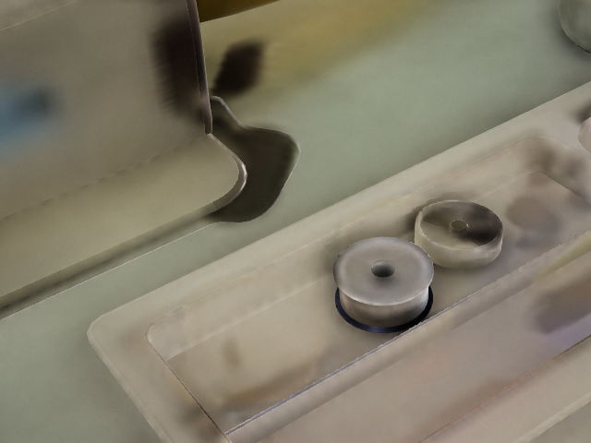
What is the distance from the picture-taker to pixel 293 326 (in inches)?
10.15

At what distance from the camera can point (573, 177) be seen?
293 mm

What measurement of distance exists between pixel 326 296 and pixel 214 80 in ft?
0.342

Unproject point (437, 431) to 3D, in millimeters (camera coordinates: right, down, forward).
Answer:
(30, 45, 214)

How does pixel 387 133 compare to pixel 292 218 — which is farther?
pixel 387 133

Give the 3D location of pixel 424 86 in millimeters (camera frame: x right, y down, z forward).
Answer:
(42, -44, 325)

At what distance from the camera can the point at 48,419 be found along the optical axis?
0.741 ft

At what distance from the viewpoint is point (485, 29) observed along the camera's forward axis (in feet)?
1.155

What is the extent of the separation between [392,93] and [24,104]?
11.7 cm

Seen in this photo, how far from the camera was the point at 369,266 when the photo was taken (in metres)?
0.257

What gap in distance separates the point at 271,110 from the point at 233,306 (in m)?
0.084

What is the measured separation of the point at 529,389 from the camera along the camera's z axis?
0.726 feet

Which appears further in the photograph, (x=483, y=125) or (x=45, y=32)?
(x=483, y=125)

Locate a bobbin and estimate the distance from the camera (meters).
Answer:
(375,297), 0.248 meters

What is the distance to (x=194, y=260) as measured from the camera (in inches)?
10.44

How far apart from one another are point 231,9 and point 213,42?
0.059 metres

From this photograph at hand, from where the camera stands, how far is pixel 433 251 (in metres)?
0.270

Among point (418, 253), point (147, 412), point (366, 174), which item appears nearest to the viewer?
point (147, 412)
